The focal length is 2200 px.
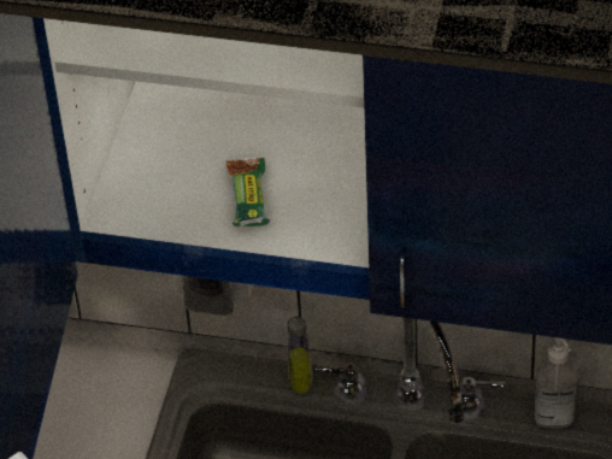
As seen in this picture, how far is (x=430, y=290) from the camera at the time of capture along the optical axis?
3106 mm

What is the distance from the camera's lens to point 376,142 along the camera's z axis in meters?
2.908

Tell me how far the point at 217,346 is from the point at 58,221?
2.753 feet

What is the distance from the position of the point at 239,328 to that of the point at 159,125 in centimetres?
62.1

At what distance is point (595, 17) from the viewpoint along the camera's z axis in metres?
1.841

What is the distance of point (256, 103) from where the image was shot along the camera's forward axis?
3.370m

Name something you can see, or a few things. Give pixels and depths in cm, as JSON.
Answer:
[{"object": "green snack bar", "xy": [246, 192], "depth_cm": 321.3}, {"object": "cupboard door", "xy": [10, 195], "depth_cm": 280.9}, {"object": "dish soap bottle", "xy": [301, 365], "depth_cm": 373.8}, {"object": "clear pump bottle", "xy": [548, 409], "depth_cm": 368.0}]

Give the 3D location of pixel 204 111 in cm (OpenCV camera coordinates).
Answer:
(-15.5, -18.0, 336.3)

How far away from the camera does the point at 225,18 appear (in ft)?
6.033

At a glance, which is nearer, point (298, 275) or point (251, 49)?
point (251, 49)

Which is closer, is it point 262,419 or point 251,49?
point 251,49

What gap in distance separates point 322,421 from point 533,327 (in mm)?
749

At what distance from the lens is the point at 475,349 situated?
3772 millimetres

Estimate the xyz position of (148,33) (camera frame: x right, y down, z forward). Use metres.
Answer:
(-0.214, -0.268, 3.001)

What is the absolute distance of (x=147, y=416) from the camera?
378.3 centimetres

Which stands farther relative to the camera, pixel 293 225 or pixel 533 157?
pixel 293 225

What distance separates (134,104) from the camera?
338.0 cm

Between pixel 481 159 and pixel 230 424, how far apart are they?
1099 millimetres
